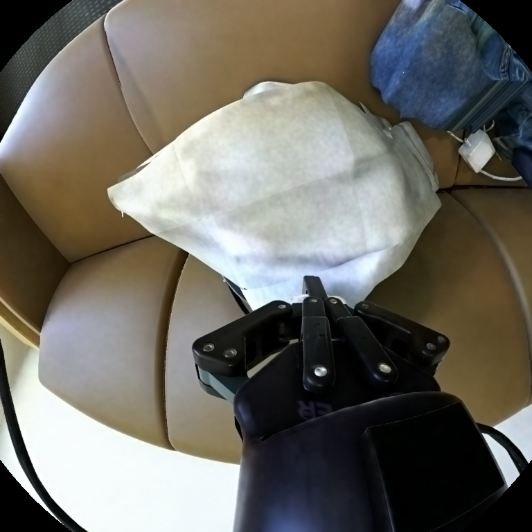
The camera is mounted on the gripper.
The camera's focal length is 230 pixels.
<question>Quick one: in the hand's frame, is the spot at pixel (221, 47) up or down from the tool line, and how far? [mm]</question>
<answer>For the arm to point straight at the spot at pixel (221, 47), its up/down shift in the gripper frame is 261 mm up.</answer>
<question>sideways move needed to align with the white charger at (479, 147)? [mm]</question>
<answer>For the white charger at (479, 147): 346 mm to the right.</answer>
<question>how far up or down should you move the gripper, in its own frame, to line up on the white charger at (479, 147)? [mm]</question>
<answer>For the arm to point straight at the white charger at (479, 147), its up/down shift in gripper coordinates is 191 mm up.</answer>
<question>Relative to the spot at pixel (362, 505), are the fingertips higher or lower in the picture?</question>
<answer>The fingertips are higher in the picture.</answer>
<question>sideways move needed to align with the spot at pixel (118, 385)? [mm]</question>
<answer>For the spot at pixel (118, 385): 294 mm to the left.</answer>
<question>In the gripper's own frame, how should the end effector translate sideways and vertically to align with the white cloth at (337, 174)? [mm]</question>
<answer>To center the white cloth at (337, 174) on the tool axis, the gripper moves 19 mm to the right and 85 mm up.</answer>
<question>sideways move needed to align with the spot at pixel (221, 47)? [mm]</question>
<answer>For the spot at pixel (221, 47): 92 mm to the left.</answer>
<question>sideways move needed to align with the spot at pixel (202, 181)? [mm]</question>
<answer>For the spot at pixel (202, 181): 79 mm to the left.</answer>
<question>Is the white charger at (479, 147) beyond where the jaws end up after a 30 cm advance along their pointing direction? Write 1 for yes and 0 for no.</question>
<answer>0</answer>
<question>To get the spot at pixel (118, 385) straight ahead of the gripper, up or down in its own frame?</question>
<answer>For pointing at the spot at pixel (118, 385), the required vertical shift in gripper coordinates is down.</answer>
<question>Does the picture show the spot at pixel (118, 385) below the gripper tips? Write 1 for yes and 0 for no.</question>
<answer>1.</answer>
